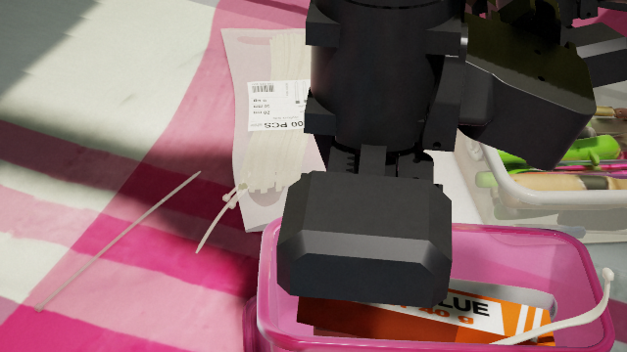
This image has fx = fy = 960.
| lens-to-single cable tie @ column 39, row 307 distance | 56.4 centimetres. |
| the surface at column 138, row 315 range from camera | 57.2 centimetres. |
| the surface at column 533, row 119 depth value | 36.9 centimetres. |
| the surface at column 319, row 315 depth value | 53.7 centimetres. |
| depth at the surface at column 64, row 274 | 59.2 centimetres. |
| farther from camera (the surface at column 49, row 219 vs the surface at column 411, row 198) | The surface at column 49, row 219. |
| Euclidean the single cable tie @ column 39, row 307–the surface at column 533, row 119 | 33.0 centimetres. |
